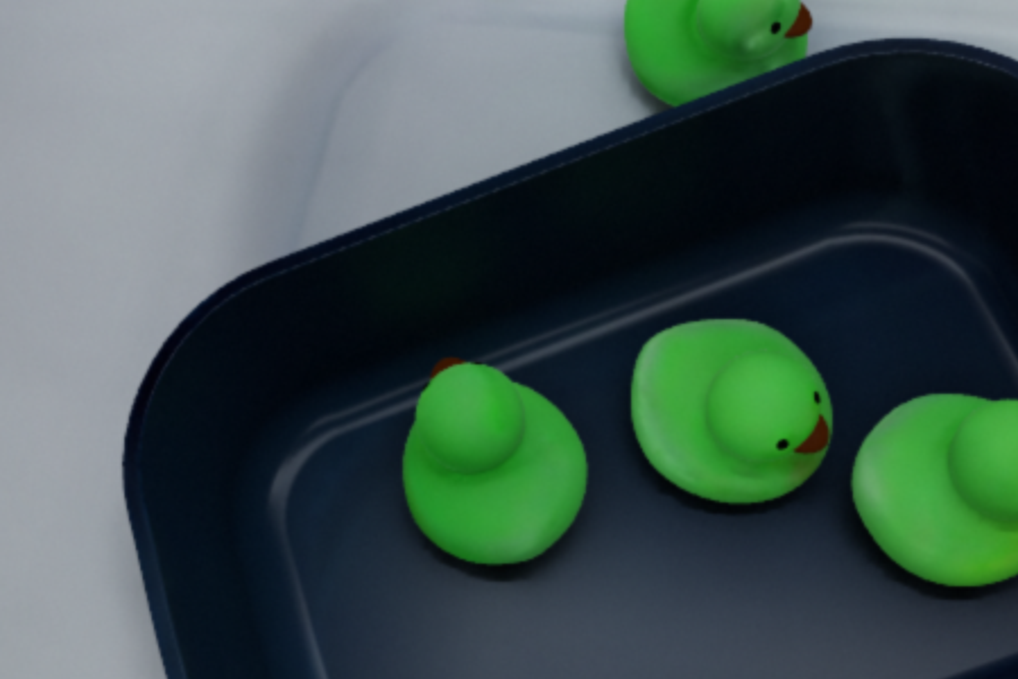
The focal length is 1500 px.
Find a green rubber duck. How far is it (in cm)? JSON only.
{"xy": [512, 462], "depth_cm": 38.5}
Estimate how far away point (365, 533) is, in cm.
41.1
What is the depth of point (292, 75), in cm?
47.5
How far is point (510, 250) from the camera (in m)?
0.391
